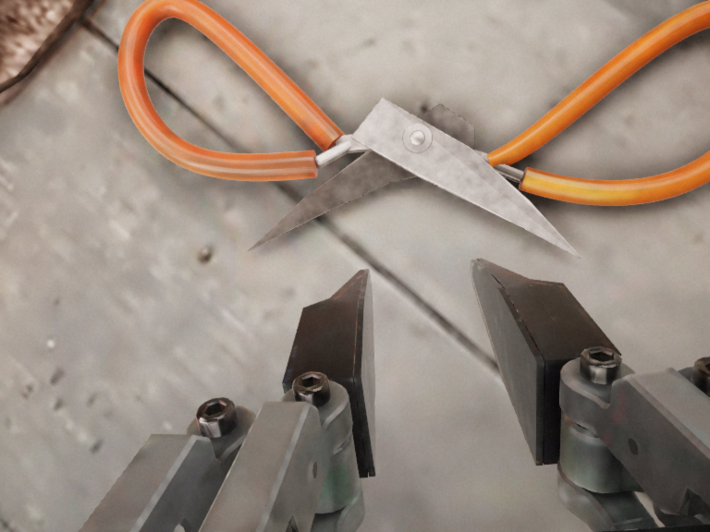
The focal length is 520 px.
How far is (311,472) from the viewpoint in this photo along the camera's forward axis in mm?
61

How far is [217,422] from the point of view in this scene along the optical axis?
6.7 centimetres

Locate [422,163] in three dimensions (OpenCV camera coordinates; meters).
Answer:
(0.025, -0.037, 0.187)

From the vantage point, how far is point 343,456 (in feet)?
0.239

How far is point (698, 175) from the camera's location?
0.566 feet

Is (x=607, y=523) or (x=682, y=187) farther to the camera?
(x=682, y=187)

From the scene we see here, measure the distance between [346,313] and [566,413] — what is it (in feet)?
0.141

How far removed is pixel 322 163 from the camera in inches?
7.39

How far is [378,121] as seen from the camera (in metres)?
0.188

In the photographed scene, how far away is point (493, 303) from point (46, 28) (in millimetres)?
209

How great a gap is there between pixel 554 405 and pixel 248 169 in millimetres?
139

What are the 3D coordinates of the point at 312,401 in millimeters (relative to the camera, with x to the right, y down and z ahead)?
(-6, 19, 71)

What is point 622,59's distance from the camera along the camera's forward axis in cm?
17.7

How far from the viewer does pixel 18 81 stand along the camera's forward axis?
219 millimetres

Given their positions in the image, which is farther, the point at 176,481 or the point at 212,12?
the point at 212,12

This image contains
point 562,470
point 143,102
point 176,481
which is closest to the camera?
point 176,481

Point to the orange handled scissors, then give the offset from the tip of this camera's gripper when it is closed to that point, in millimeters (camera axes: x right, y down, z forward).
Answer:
[394,137], offset (-3, -49, 50)
